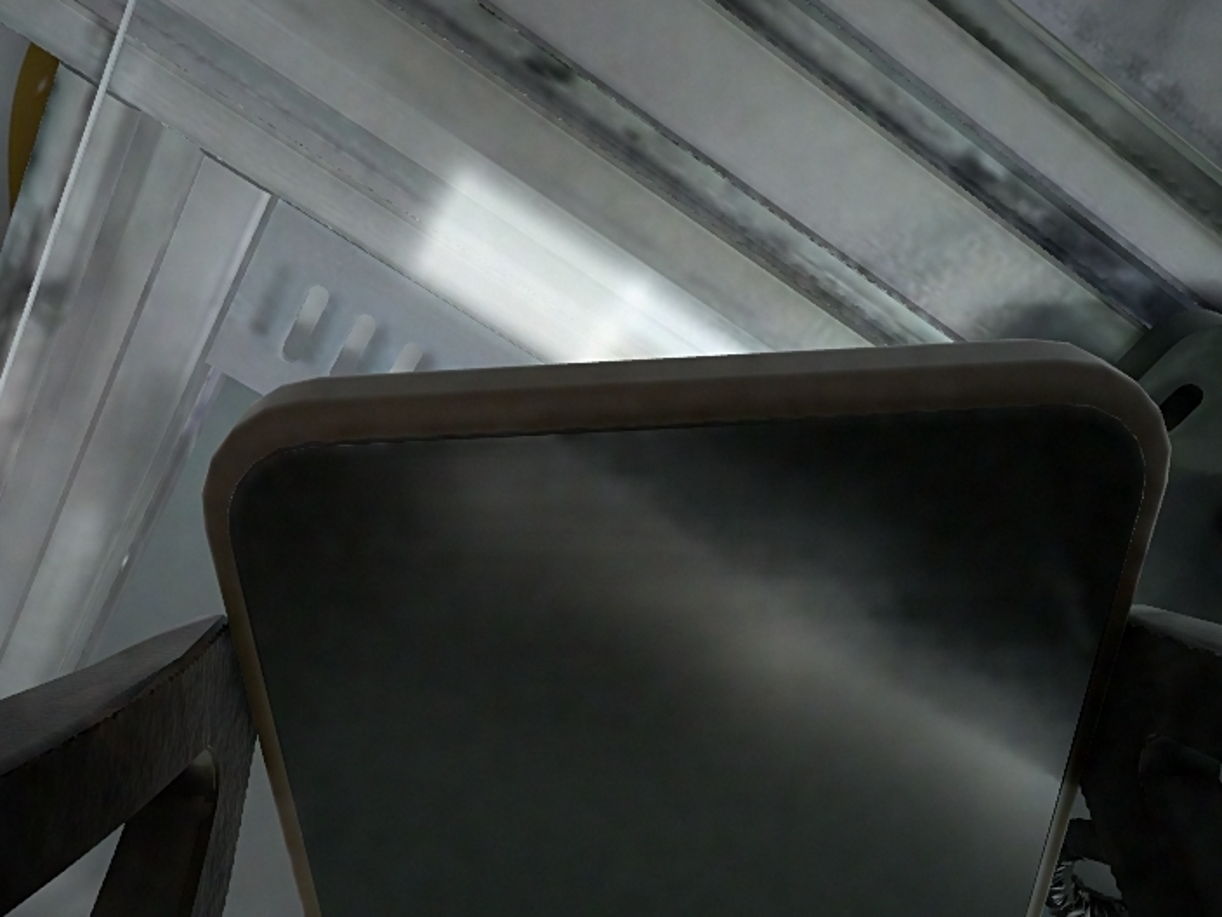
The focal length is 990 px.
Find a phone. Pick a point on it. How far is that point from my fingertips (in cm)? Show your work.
Where the fingertips would meet: pixel (664, 650), depth: about 9.5 cm
Phone: pixel (740, 898), depth: about 10.0 cm
Forward = object depth - fingertip depth = 10.0 - 9.5 = 0.5 cm
Right of the fingertips: about 0.8 cm
Down from the fingertips: about 2.5 cm
Straight-line distance = sqrt(forward^2 + right^2 + down^2) = sqrt(0.5^2 + 0.8^2 + 2.5^2) = 2.7 cm
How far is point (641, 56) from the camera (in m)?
0.175
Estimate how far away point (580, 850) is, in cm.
9.6
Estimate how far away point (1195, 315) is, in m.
0.185
